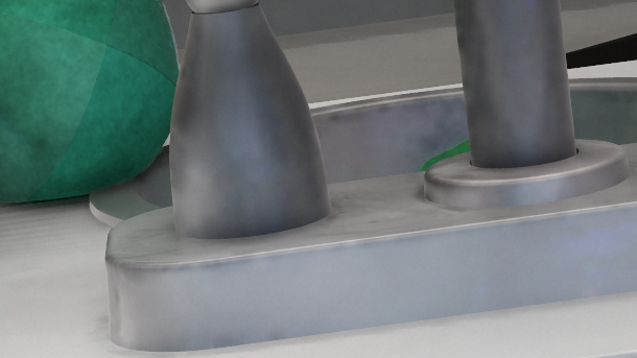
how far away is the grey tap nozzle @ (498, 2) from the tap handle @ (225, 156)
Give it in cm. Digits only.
5.6
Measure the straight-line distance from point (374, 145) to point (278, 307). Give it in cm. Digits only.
22.5
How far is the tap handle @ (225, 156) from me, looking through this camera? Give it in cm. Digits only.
48.0
